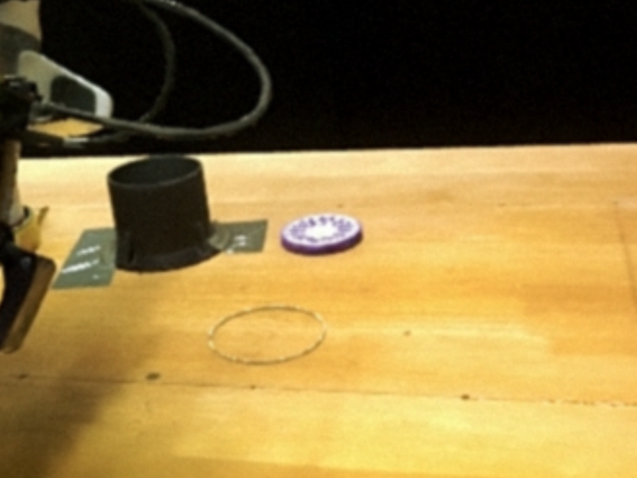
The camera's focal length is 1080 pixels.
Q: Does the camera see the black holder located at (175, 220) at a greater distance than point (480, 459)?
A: Yep.
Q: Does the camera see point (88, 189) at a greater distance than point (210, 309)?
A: Yep.
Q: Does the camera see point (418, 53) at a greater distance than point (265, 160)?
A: Yep.
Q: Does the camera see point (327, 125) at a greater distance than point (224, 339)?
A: Yep.
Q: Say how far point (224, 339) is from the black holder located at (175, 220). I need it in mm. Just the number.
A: 148
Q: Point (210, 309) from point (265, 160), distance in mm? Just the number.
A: 329
